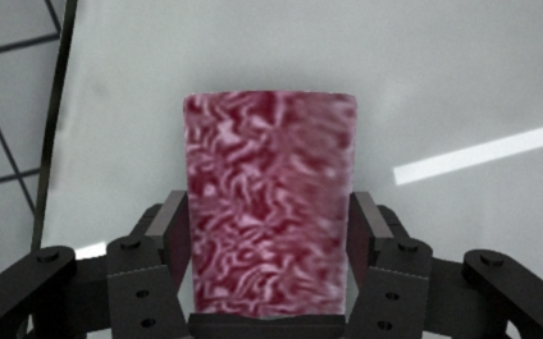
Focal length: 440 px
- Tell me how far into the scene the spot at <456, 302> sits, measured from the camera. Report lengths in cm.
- Around 11 cm
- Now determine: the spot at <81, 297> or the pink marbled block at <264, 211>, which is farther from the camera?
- The pink marbled block at <264, 211>
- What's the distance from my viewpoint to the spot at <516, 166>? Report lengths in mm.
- Around 175 mm
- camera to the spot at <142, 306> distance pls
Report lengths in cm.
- Around 8 cm
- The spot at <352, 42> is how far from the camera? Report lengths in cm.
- Around 16 cm
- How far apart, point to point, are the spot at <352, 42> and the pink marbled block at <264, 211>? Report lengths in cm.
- Around 7 cm
